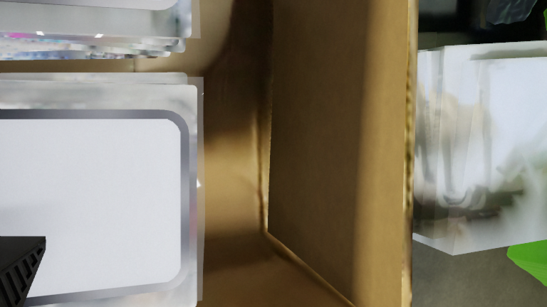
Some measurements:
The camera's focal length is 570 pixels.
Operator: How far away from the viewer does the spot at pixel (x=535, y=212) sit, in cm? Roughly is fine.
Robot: 105 centimeters
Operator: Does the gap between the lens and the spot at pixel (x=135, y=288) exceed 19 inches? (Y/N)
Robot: N
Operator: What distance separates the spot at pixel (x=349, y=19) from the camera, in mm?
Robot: 339 millimeters
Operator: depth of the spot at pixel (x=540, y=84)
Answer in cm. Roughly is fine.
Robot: 101 centimeters
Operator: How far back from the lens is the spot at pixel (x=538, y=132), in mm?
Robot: 1025 millimeters
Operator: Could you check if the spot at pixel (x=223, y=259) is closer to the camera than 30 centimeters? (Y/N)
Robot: N
